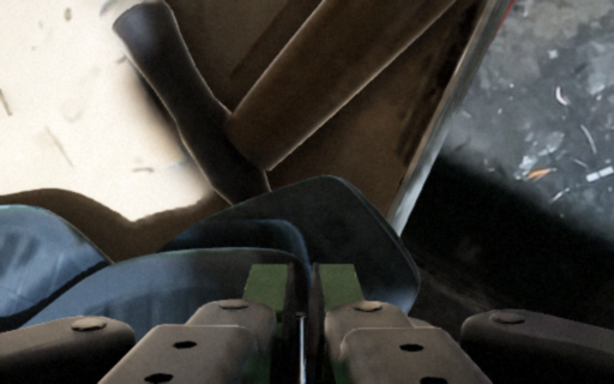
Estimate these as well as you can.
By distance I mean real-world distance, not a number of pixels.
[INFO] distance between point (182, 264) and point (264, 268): 4 in
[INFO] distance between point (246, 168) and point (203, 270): 2 in
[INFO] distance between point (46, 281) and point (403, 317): 8 in
